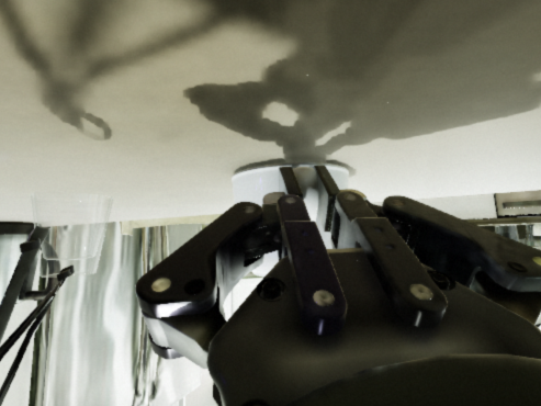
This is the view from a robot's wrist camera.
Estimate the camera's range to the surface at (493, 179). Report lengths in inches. It's about 11.2 in away.
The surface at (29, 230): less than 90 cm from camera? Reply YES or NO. YES
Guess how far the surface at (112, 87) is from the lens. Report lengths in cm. It's 9.2 cm away.
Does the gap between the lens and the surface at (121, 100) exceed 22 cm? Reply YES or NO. NO
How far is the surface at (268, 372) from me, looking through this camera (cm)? I'd estimate 6.4 cm.
